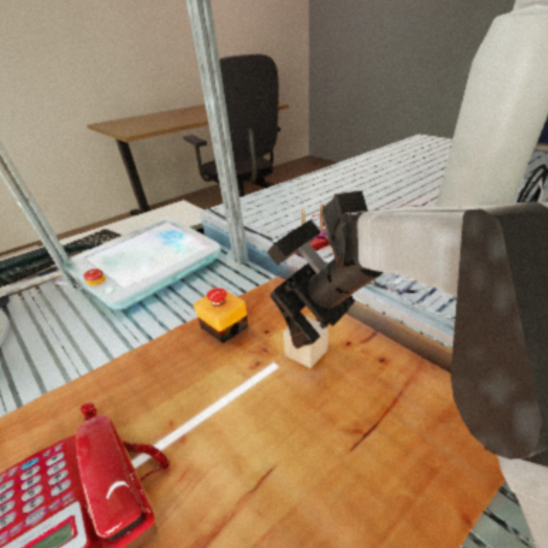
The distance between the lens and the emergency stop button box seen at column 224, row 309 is 25.2 in.
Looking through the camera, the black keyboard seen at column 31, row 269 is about 36.4 in away.
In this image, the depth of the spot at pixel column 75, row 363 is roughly 25.0 in.
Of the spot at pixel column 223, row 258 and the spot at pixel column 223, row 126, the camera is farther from the spot at pixel column 223, row 258.
